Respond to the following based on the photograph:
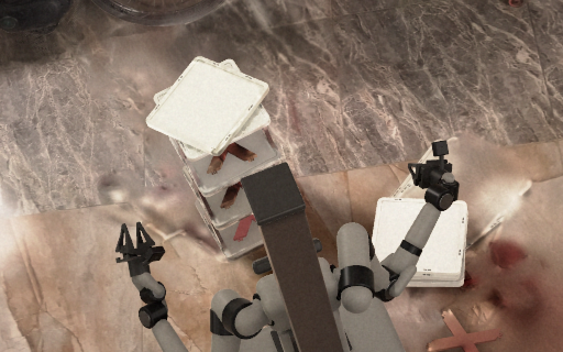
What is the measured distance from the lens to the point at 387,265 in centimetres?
376.0

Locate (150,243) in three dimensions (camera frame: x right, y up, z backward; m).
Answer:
(-0.359, -0.185, -3.688)

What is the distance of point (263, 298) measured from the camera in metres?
3.424

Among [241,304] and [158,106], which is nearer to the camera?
[241,304]

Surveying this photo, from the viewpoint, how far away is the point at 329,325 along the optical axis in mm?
3251

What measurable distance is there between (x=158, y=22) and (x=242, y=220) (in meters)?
0.956

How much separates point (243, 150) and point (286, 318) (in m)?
0.735

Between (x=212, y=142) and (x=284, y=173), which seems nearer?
(x=284, y=173)

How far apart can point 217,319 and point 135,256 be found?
303 millimetres

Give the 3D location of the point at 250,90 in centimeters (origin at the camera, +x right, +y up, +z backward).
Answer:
(-9.1, 24.6, -390.0)

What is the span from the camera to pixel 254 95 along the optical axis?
3.888 meters

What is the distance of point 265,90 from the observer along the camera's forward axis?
3.886 metres

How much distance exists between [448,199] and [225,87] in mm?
727

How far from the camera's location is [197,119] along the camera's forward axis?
152.40 inches

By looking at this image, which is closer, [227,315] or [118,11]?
[227,315]

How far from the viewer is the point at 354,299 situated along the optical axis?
3.390 meters

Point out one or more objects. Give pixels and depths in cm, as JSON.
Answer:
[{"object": "white plastic shelf tray", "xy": [192, 107], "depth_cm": 389.9}, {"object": "assembled shelf rack", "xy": [208, 208], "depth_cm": 411.4}]

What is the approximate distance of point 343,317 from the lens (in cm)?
385.9
